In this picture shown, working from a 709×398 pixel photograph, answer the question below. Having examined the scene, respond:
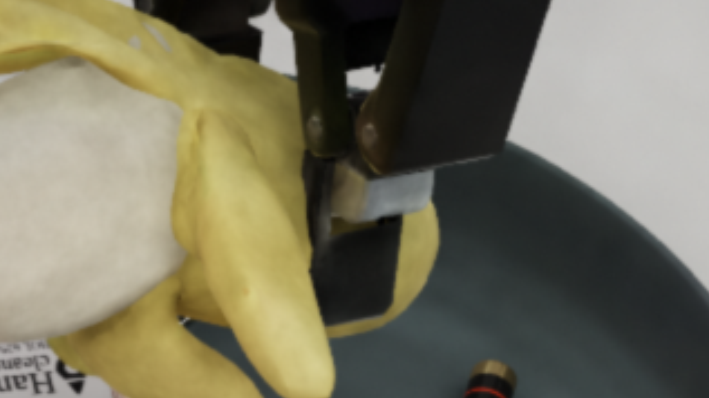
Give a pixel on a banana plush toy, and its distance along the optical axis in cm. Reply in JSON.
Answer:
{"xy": [126, 130], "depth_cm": 131.6}

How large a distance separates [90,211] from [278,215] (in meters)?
0.04

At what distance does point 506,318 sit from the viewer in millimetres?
1517

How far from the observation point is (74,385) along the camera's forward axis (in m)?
1.47

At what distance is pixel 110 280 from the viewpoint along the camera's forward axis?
131.7 cm

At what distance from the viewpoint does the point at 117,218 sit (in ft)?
4.30

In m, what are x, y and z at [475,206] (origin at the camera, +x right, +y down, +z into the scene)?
(0.027, 0.002, 1.521)

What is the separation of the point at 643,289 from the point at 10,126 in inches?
9.08

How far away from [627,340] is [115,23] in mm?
215

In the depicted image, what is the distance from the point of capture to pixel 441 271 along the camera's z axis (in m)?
1.52

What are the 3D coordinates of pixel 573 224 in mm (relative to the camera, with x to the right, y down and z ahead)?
(48, 6, 1509)

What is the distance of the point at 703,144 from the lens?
1.57 meters

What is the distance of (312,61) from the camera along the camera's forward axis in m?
1.32

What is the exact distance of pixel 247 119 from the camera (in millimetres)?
1331
